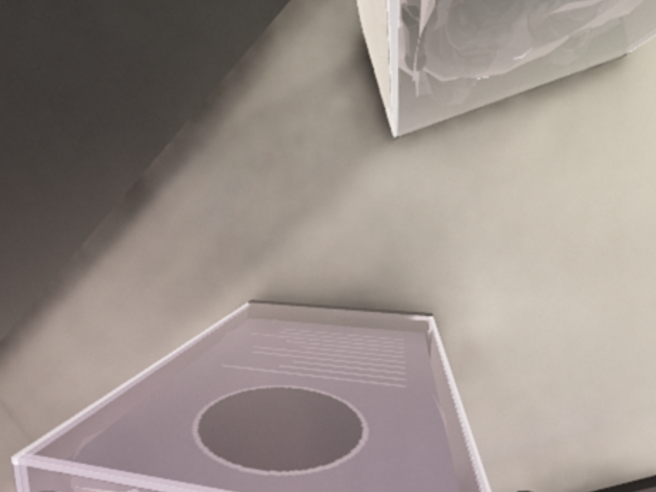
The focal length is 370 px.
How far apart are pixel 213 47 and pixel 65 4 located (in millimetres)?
43

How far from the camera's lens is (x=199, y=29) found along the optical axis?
0.098 metres

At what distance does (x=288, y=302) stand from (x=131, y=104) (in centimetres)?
10.3

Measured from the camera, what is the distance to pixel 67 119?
9.0 cm

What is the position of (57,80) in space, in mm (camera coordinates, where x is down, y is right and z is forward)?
(-35, -59, 80)

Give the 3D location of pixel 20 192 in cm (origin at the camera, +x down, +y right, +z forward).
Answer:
(-1.4, -8.2, 9.6)

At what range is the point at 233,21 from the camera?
106mm

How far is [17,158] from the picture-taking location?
0.287 feet

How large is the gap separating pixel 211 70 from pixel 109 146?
0.038m

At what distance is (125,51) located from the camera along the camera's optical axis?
0.285 feet

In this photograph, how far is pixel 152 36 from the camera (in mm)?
89

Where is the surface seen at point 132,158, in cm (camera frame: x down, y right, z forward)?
(-2.8, -6.5, 12.0)

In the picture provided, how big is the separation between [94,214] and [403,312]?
127 mm

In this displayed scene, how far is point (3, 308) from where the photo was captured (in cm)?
13.4

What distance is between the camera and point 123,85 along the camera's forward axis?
94mm

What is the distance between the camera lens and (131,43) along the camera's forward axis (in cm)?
8.6
